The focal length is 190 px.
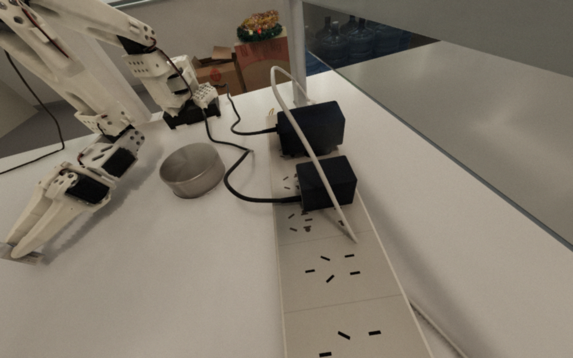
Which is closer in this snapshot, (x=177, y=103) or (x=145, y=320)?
(x=145, y=320)

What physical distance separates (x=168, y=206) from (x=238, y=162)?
124 mm

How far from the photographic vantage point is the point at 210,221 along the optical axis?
0.730ft

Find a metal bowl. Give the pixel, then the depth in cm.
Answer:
(187, 178), 22.8 cm

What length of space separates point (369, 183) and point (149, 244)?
0.26 metres

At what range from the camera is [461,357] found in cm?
12.7

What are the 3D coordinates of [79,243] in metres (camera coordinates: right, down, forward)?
(-0.250, 0.078, 0.228)

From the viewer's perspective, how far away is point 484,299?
14.4 cm

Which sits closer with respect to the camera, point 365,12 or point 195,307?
point 365,12

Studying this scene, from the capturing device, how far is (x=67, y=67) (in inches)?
7.45

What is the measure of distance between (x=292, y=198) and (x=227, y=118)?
0.28m

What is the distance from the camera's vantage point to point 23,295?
19.6cm

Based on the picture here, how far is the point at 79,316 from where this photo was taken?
17.5 cm

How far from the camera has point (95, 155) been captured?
23.2 cm

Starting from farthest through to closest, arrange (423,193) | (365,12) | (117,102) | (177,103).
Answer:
1. (177,103)
2. (117,102)
3. (423,193)
4. (365,12)

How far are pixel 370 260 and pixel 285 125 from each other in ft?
0.47

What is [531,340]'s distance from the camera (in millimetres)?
127

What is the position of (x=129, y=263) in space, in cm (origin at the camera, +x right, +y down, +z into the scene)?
(-16.8, 9.1, 20.2)
